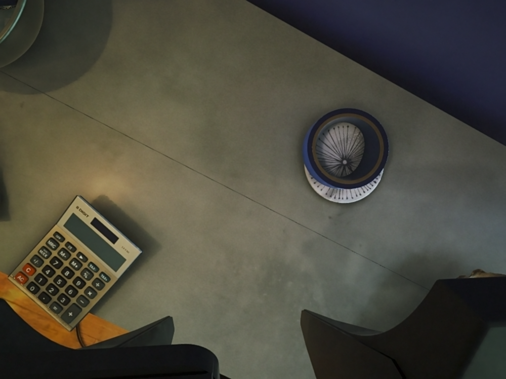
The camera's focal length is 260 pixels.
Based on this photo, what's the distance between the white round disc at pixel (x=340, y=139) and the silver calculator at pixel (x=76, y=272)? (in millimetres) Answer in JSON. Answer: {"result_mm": 362}
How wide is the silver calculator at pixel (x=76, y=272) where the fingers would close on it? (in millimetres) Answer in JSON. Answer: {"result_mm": 100}
